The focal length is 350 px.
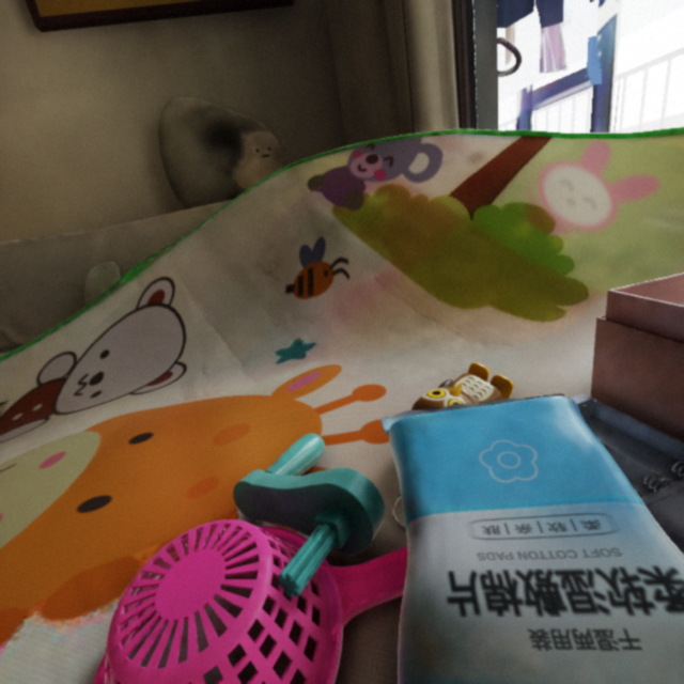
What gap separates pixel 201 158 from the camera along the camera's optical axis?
3.445ft

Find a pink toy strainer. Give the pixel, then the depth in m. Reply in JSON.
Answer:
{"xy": [169, 596], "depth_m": 0.104}

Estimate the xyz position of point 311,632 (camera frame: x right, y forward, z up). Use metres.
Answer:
(-0.009, 0.108, -0.089)

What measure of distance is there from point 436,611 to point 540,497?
43 mm

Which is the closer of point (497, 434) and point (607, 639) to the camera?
point (607, 639)

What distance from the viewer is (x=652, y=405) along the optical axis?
161 mm

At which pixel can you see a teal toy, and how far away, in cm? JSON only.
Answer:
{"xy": [328, 504], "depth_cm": 13.3}

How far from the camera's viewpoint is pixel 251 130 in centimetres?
106.1

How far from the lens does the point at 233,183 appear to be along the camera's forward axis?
1088mm

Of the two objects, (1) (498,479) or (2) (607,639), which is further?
(1) (498,479)

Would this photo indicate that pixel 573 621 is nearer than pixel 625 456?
Yes

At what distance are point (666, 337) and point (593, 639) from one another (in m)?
0.131

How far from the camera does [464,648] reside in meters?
0.079

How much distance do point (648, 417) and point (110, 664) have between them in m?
0.223

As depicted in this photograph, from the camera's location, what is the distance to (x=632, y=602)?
78 mm

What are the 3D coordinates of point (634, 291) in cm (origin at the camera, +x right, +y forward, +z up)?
(14.6, 17.5, 2.5)

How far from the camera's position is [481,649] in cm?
7.8

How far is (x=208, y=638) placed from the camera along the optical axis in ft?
0.302

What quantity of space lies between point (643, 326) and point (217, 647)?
0.661ft
